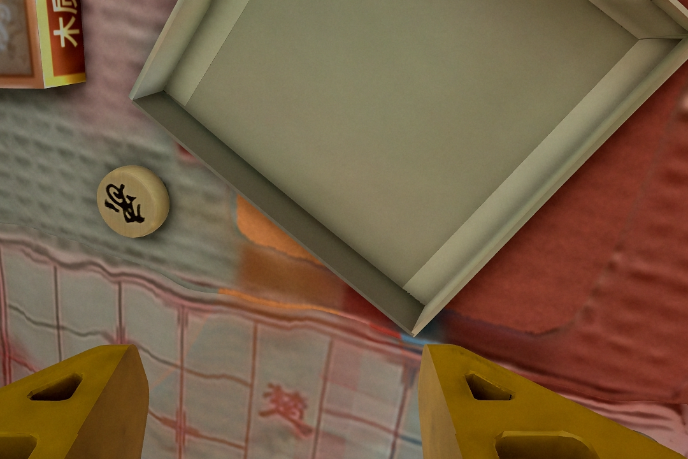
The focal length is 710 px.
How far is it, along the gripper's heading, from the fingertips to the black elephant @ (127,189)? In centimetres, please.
The black elephant @ (127,189): 13.1 centimetres.
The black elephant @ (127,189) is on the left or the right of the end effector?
Easy: left.
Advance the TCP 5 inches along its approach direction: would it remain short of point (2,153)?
Yep.
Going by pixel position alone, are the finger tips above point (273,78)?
Nope.
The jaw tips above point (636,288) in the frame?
Nope.
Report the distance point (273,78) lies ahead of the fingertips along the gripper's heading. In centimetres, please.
Something like 13.7 centimetres.
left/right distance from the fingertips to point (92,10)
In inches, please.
Should be 3.0 inches to the left.
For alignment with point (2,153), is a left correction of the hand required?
Yep.
